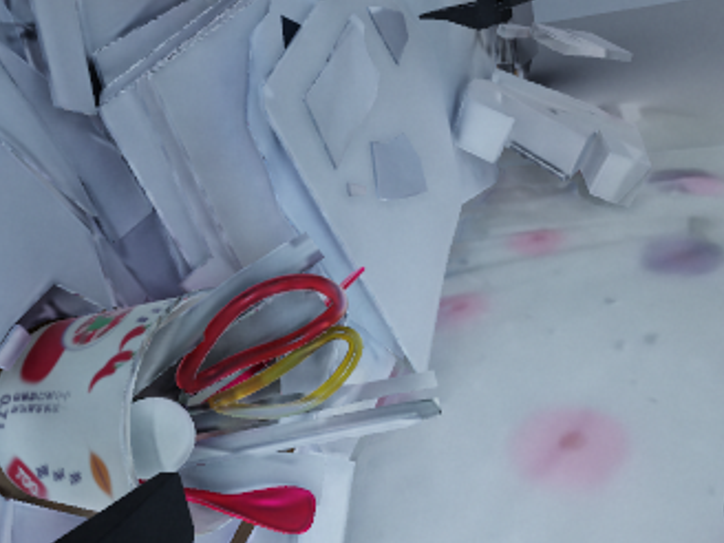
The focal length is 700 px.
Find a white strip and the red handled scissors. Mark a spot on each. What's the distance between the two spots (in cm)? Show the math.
White strip: pixel (219, 466), depth ≈ 37.6 cm
Red handled scissors: pixel (206, 378), depth ≈ 36.3 cm
Gap in the image plane ≈ 4.9 cm
Depth gap = 37.6 - 36.3 = 1.3 cm
Total distance = √(gap in the image plane² + depth gap²) = √(4.9² + 1.3²) = 5.1 cm
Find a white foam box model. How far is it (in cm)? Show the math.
Pixel: (559, 146)
Edges: (461, 102), (648, 174)
Apparent size = √((648 - 461)² + (174 - 102)²) = 200 px
True size ≈ 26.0 cm
Depth = focal length · true size / apparent size = 700 · 26.0 / 200 = 91.0 cm
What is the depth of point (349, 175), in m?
0.575
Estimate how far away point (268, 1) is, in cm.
51.3
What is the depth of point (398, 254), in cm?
65.1
